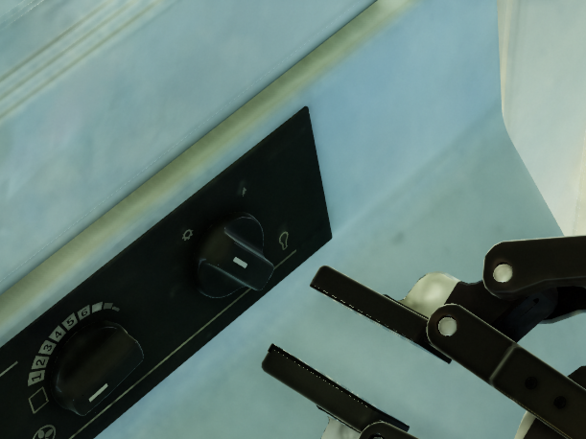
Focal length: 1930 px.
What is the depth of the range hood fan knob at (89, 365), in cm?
50.7
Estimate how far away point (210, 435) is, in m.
0.541
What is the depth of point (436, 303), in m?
0.482
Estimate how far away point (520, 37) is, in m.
0.613
